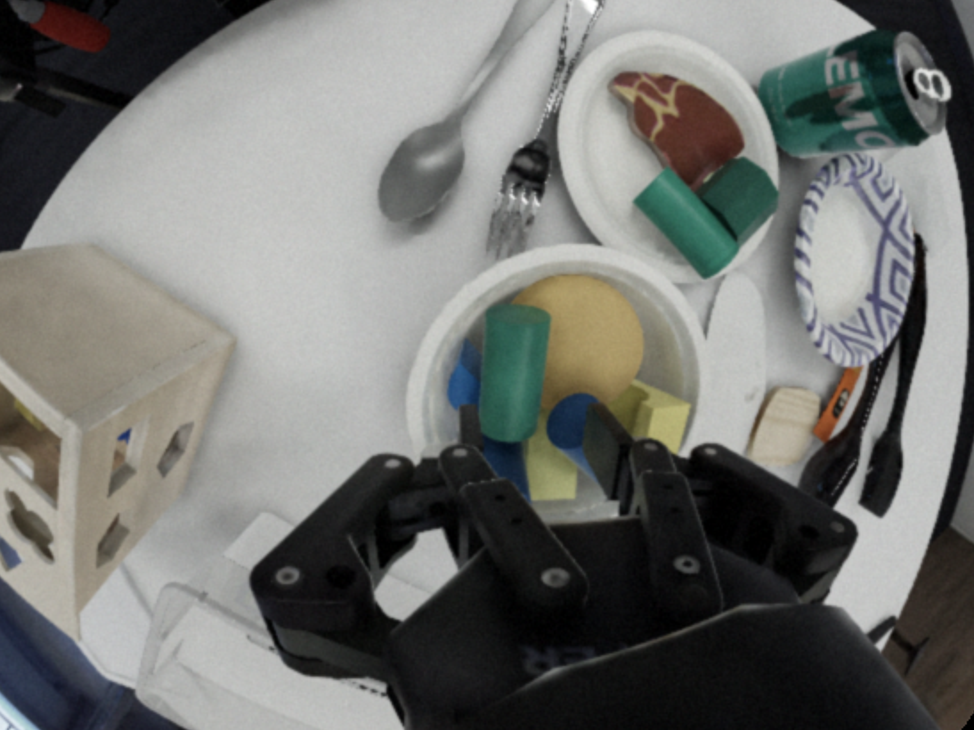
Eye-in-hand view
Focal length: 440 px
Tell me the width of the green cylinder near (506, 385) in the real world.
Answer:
2.9 centimeters.
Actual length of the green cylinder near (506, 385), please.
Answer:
6.5 centimeters.
